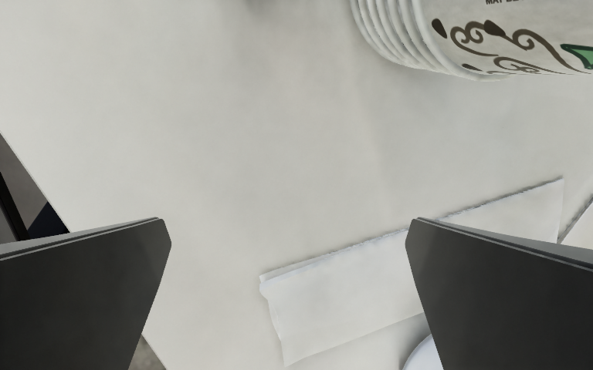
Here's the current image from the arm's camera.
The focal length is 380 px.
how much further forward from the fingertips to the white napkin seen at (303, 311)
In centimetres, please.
5.6
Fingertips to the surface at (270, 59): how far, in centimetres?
11.2
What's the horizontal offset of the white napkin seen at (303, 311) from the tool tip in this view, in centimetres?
right: 0.7
